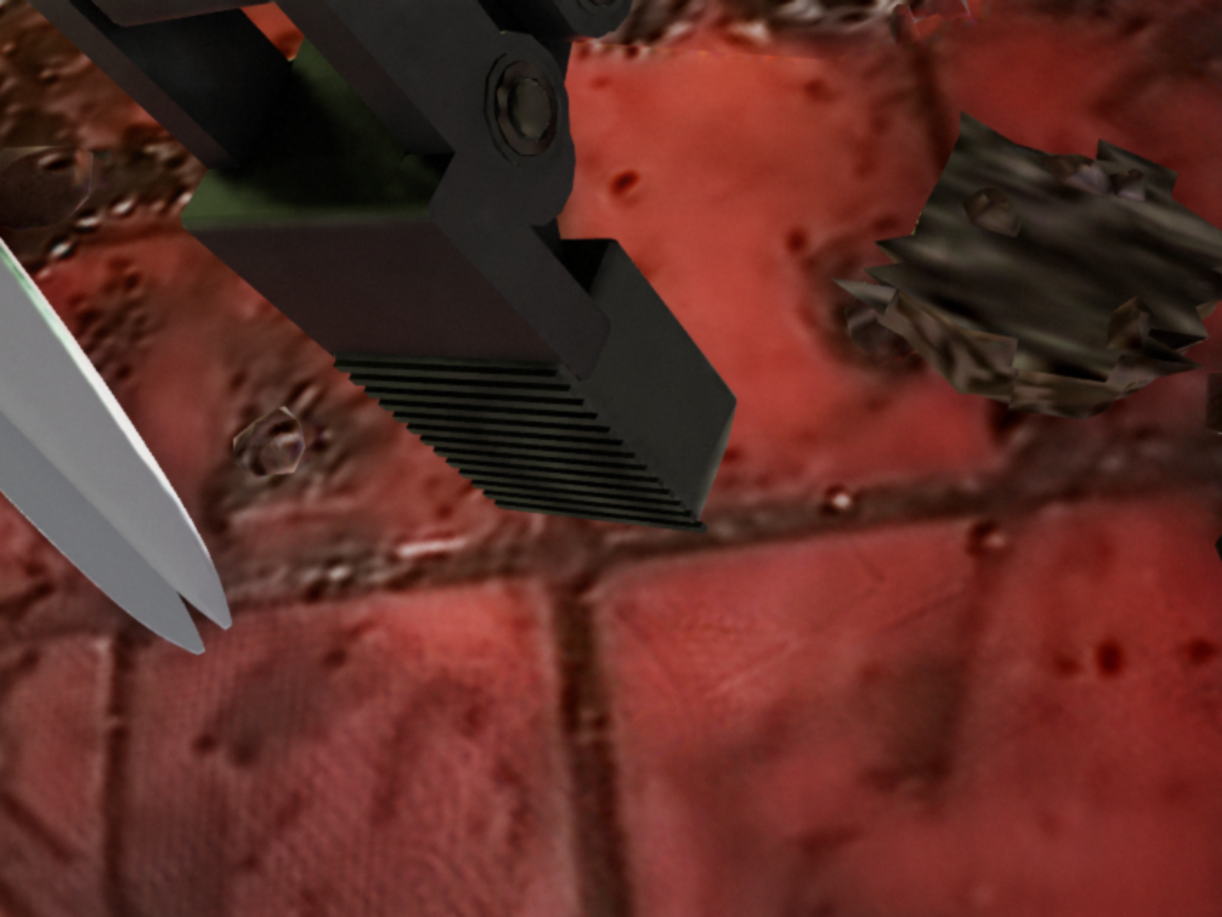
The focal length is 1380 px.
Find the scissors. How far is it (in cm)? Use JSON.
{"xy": [36, 439], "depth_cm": 14.7}
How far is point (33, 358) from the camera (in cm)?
14.9
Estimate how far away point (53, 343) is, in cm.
15.0
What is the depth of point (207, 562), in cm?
14.0
